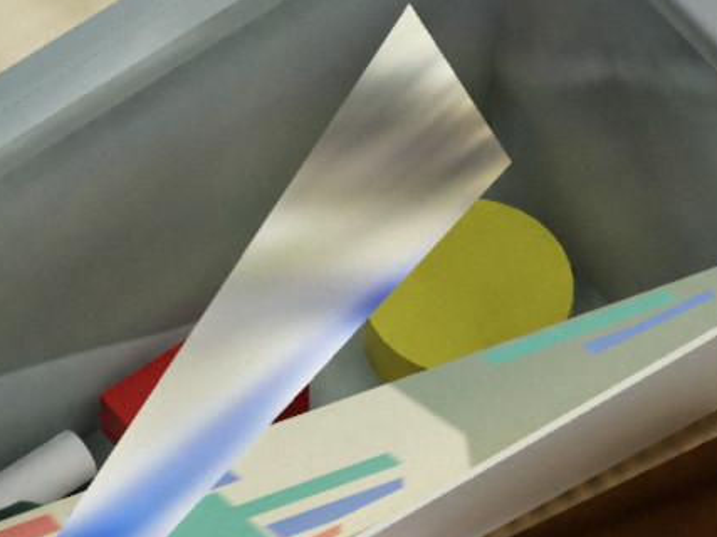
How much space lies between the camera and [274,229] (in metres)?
1.69

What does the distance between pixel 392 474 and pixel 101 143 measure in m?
0.21

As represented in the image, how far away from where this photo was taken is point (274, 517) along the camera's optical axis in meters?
1.76

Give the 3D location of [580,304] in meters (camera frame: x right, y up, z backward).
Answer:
(0.066, -0.011, -2.052)

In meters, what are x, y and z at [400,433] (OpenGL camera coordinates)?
(0.011, -0.043, -1.809)

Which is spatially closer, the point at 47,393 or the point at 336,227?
the point at 336,227

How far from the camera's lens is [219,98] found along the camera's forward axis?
1952mm

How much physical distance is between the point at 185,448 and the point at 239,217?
36.3 cm

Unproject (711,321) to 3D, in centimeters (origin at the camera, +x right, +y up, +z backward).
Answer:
(9.1, -1.4, -179.1)

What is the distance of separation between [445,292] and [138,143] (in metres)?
0.13

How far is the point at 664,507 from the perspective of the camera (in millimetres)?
1894

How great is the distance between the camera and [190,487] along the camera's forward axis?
5.350 ft

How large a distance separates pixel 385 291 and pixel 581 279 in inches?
15.85

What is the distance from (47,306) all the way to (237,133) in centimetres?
7.3

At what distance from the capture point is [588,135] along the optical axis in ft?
6.59

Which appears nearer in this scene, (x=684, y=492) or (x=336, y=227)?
(x=336, y=227)

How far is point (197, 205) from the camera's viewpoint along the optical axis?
78.03 inches

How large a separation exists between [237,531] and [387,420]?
0.292 feet

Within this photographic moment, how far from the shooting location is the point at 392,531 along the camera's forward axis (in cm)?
161.7

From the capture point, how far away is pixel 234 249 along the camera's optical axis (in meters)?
2.01
